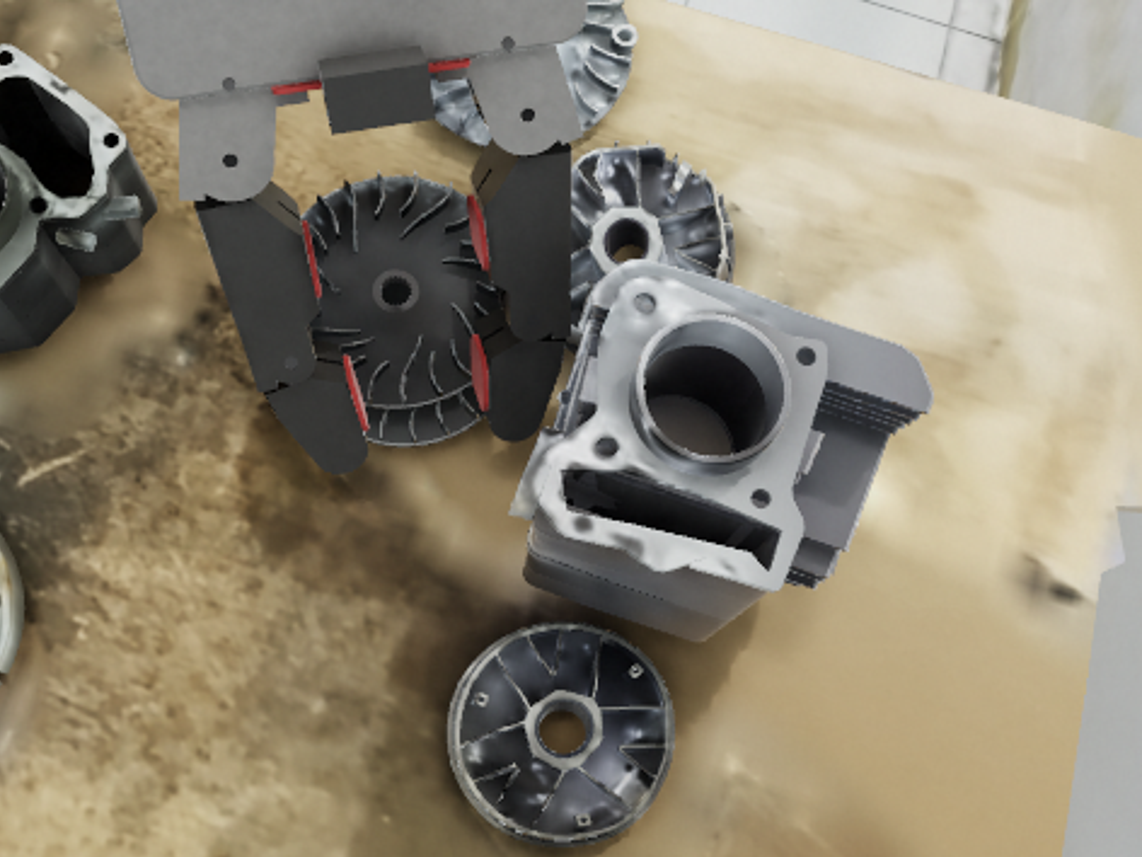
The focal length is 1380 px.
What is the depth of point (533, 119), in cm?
56.5
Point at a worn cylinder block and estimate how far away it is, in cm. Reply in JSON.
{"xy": [25, 206], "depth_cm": 62.8}
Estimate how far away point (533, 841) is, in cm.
63.0
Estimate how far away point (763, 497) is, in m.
0.524
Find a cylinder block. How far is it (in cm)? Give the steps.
Pixel: (681, 618)
Opposite edges: (525, 563), (713, 634)
Size in the image = √((713 - 525)² + (634 - 563)²) = 201 px
Physical size ≈ 9.2 cm
Depth = focal length × physical size / size in the image = 1380 × 9.2 / 201 = 63.2 cm
